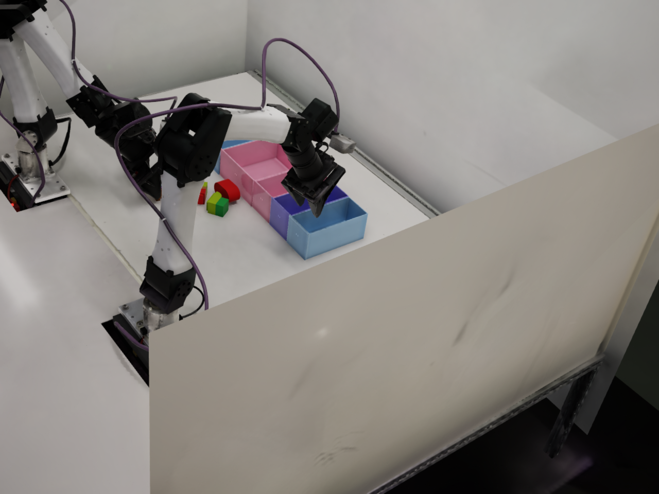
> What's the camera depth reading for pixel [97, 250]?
Roughly 6.0 feet.
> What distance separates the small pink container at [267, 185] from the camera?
The camera is 6.6 feet from the small pink container at [267, 185].
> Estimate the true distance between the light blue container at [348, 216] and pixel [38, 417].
About 2.8 feet, straight-line.
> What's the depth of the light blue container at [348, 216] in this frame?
That's 6.6 feet.
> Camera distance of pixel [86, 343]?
Pixel [86, 343] sits about 5.3 feet away.
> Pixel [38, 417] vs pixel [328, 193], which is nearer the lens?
Pixel [38, 417] is closer to the camera.
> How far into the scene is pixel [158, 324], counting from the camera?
Maybe 5.2 feet.
